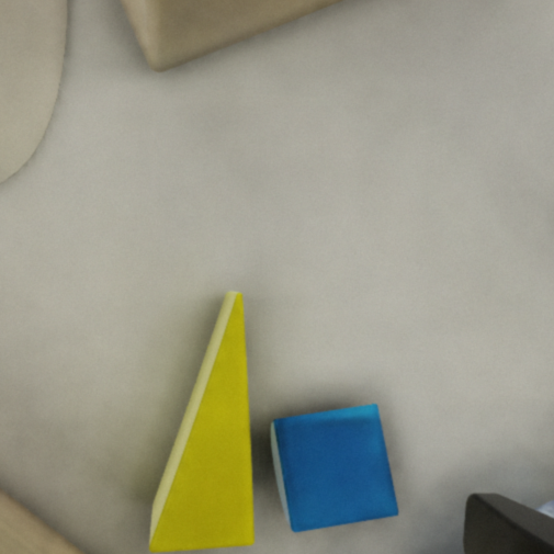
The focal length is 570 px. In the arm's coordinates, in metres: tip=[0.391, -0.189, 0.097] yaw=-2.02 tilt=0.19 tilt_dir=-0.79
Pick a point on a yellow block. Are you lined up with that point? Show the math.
Yellow block: pixel (191, 506)
Spot straight below the gripper: (197, 447)
Gap right in the picture ≈ -0.001 m
Gap up in the picture ≈ -0.014 m
Picture right, in the arm's axes = (cos(yaw), sin(yaw)) = (cos(-2.02), sin(-2.02)) = (-0.434, -0.901)
Picture up, in the arm's axes = (-sin(yaw), cos(yaw)) = (0.901, -0.434)
Move = gap right · picture right + gap up · picture up = -0.001 · (-0.434, -0.901) + (-0.014) · (0.901, -0.434) = (-0.012, 0.007) m
Goal = tip + move = (0.391, -0.189) + (-0.012, 0.007) = (0.379, -0.182) m
Distance to move = √((-0.012)² + 0.007²) = 0.014 m
Lined up (within 0.02 m)? 0.014 < 0.02, so yes
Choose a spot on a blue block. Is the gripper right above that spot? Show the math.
Blue block: pixel (336, 472)
Spot straight below the gripper: (197, 447)
Gap right in the picture ≈ 0.038 m
Gap up in the picture ≈ -0.012 m
Picture right, in the arm's axes = (cos(yaw), sin(yaw)) = (cos(-2.02), sin(-2.02)) = (-0.434, -0.901)
Picture up, in the arm's axes = (-sin(yaw), cos(yaw)) = (0.901, -0.434)
Move = gap right · picture right + gap up · picture up = 0.038 · (-0.434, -0.901) + (-0.012) · (0.901, -0.434) = (-0.027, -0.029) m
Goal = tip + move = (0.391, -0.189) + (-0.027, -0.029) = (0.364, -0.218) m
Distance to move = √((-0.027)² + (-0.029)²) = 0.040 m
Lined up (within 0.02 m)? 0.040 ≥ 0.02, so no
